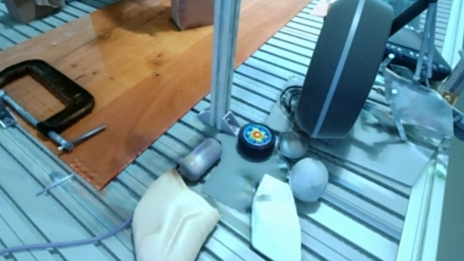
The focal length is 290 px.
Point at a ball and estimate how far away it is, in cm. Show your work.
Location: (304, 186)
Edge pixels: (308, 157), (308, 201)
Span in pixels = 201 - 157 = 44 px
Physical span: about 6.7 cm
Distance = focal length * physical span / span in pixels = 290 * 6.7 / 44 = 44.2 cm
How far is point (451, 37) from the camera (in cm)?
85.9
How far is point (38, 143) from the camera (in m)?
0.57
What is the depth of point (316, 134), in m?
0.49
